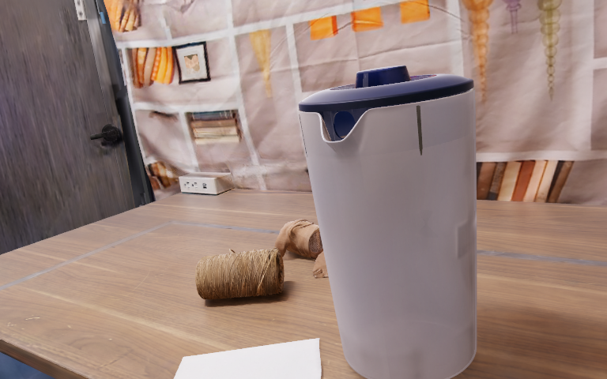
Operator: How far from the camera would you say the brown string spool near [228, 279] is?
Robot: 719 millimeters
Operator: Depth difference? the spot at pixel [479, 129] vs. the white pitcher near [410, 278].
Robot: 558 millimeters
Operator: Say the depth of the spot at pixel [505, 128].
Robot: 991 millimeters
Operator: From this vantage point, how far off is the spot at pixel [590, 200]?
Robot: 935 millimeters
Operator: Camera distance of the spot at pixel [250, 140]?
Robot: 1311 millimeters
Operator: When you look at this picture and think about how far things are from the camera, which would you say is nearer, the spot at pixel [579, 233] or the spot at pixel [194, 60]?
Robot: the spot at pixel [579, 233]
